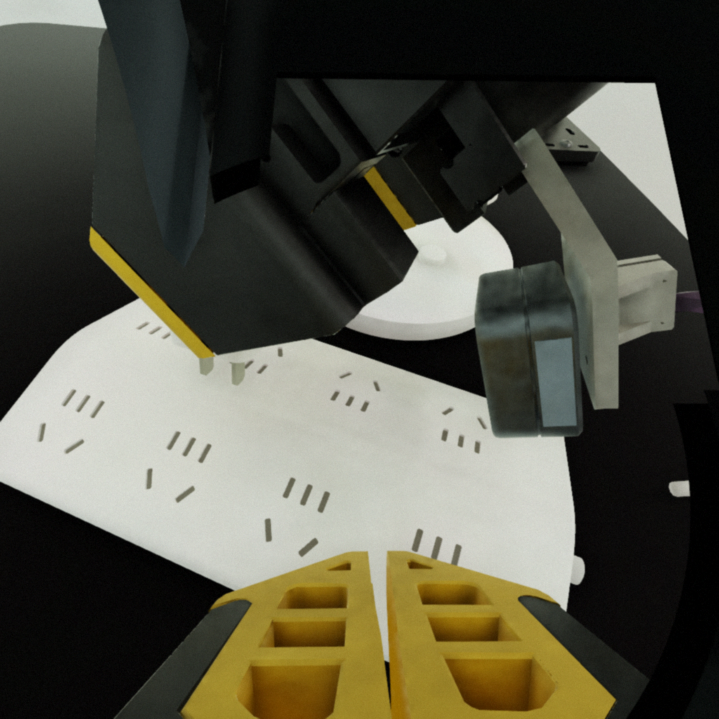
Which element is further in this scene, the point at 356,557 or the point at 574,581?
the point at 574,581

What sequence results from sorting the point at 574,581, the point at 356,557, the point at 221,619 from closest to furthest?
the point at 221,619 < the point at 356,557 < the point at 574,581

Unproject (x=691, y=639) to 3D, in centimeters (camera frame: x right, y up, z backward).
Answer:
(1.0, -0.9, -1.2)

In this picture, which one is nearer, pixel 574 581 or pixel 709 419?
pixel 709 419

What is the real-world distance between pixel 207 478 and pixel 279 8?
0.455 ft

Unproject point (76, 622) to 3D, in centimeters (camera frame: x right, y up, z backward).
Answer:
(-9.6, -8.9, -13.4)

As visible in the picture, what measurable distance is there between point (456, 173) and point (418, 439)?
0.326 feet

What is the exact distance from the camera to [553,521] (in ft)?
0.425

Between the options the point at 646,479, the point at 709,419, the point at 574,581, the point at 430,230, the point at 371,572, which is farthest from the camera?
the point at 430,230

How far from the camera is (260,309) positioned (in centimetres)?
7.9

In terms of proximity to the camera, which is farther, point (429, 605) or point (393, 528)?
point (393, 528)

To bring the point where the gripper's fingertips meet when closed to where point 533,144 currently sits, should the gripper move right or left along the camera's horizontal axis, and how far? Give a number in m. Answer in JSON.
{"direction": "right", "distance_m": 0.031}

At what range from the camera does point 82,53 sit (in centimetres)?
48.5

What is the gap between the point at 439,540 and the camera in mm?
127

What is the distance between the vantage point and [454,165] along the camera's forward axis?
68mm

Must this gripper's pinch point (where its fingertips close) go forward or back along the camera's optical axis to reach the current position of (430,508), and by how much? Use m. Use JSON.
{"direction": "forward", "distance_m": 0.038}

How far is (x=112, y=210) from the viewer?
7.7 centimetres

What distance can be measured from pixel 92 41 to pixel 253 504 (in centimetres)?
68.0

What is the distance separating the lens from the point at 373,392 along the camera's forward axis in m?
0.163

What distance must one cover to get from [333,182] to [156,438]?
11.6cm

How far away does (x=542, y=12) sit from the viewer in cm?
1.7

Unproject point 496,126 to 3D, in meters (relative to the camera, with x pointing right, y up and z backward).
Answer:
(0.022, 0.038, -0.064)

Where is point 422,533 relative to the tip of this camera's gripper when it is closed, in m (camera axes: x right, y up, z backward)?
(0.016, -0.008, -0.036)

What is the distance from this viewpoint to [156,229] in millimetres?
77

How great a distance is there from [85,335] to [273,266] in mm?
131

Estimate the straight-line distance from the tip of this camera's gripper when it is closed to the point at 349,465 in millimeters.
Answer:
46

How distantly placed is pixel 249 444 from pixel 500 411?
0.279 feet
